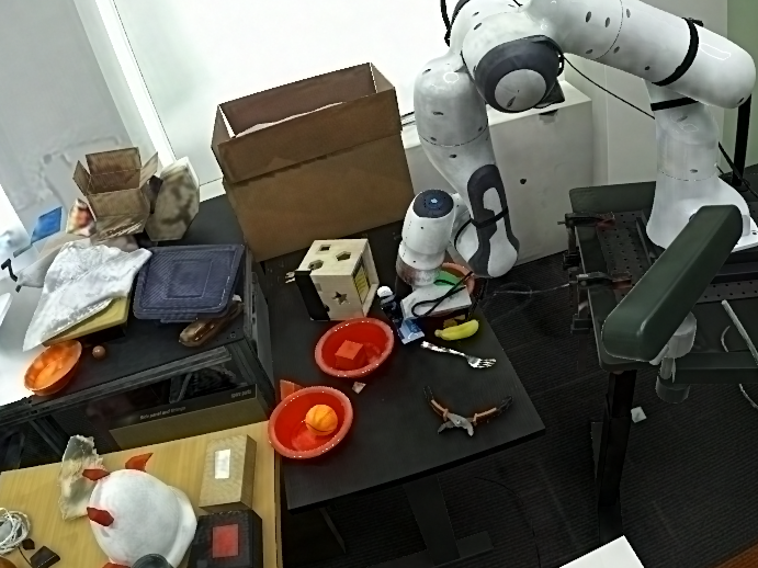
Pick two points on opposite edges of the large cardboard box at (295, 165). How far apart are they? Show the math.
True size ≈ 50.4 cm
Opposite edges: (223, 187), (401, 134)
Size in pixels = √((401 - 223)² + (187 - 134)²) = 186 px
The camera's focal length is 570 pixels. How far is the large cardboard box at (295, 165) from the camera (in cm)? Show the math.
Distance = focal length · true size / size in pixels = 570 · 50.4 / 186 = 154.5 cm
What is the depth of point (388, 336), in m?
1.210
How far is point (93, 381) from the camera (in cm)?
126.3
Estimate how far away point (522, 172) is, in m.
2.213
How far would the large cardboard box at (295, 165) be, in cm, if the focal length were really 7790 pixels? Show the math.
Distance = focal length · true size / size in pixels = 7790 · 50.4 / 186 = 2110.8 cm
